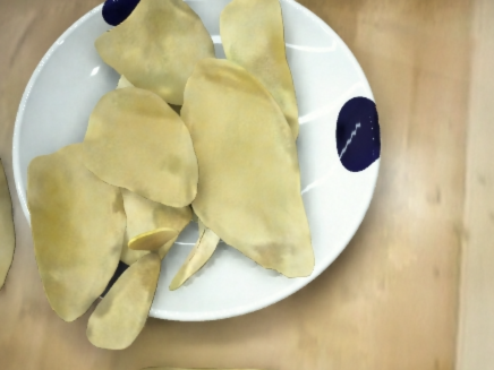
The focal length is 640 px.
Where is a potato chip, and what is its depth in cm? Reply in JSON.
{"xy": [122, 317], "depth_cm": 21.7}
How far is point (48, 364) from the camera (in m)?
0.239
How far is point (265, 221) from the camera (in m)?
0.238
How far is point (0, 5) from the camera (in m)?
0.276
